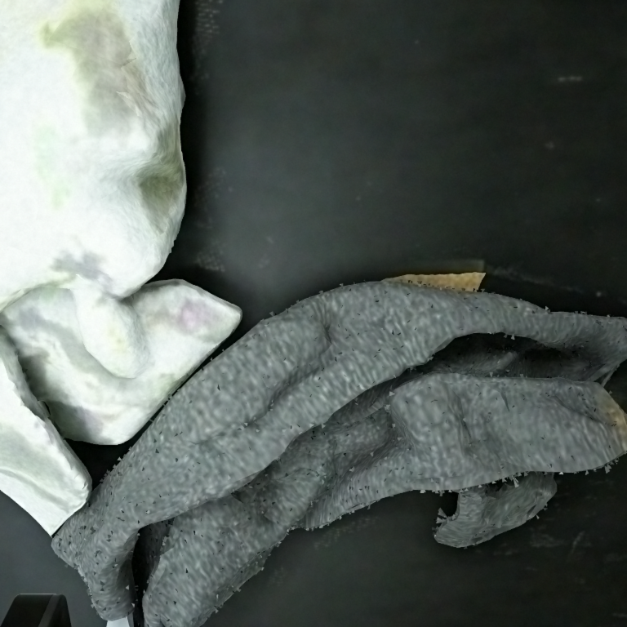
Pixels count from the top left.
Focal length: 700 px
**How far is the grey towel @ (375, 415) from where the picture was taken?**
26 centimetres.

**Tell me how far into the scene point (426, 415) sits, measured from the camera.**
24 centimetres.

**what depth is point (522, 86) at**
26 centimetres.

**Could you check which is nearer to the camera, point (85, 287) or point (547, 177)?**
Point (85, 287).

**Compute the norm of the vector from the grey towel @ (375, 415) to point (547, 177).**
11 centimetres.

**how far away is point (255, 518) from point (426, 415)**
8 centimetres.

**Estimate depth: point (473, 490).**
24 centimetres.

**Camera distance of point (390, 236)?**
27 centimetres.

